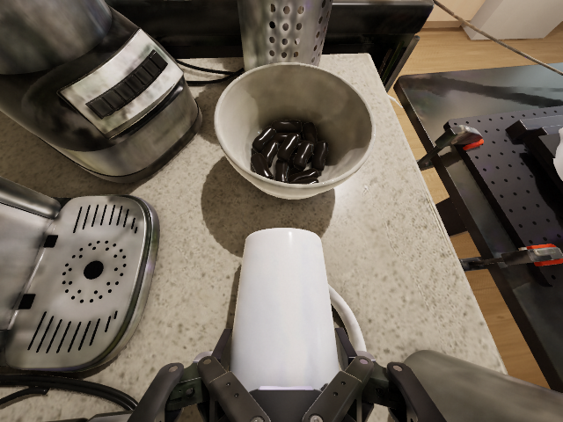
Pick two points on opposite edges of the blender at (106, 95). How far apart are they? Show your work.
Real size ≈ 14.6 cm
Endpoints: (53, 148), (159, 43)
Apparent size = sqrt((159 - 53)^2 + (148 - 43)^2) = 149 px
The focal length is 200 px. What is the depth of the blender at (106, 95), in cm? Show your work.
Distance = focal length * real size / apparent size = 200 * 14.6 / 149 = 19.6 cm
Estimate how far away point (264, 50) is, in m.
0.258
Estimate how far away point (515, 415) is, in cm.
10.6
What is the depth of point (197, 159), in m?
0.268
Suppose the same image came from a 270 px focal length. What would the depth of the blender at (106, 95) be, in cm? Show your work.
Distance = focal length * real size / apparent size = 270 * 14.6 / 149 = 26.5 cm
